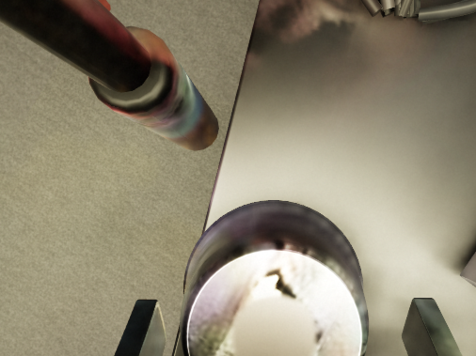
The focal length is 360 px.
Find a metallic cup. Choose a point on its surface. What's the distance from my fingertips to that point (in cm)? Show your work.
Where the fingertips would meet: at (282, 289), depth ≈ 13.9 cm
Metallic cup: at (251, 285), depth ≈ 10.9 cm
Forward = object depth - fingertip depth = 10.9 - 13.9 = -3.0 cm
Right of the fingertips ≈ -1.1 cm
Down from the fingertips ≈ -0.9 cm
Total distance = sqrt(forward^2 + right^2 + down^2) = sqrt((-3.0)^2 + (-1.1)^2 + (-0.9)^2) = 3.3 cm
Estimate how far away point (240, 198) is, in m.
0.162
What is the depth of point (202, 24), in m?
1.077
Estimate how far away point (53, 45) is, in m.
0.088
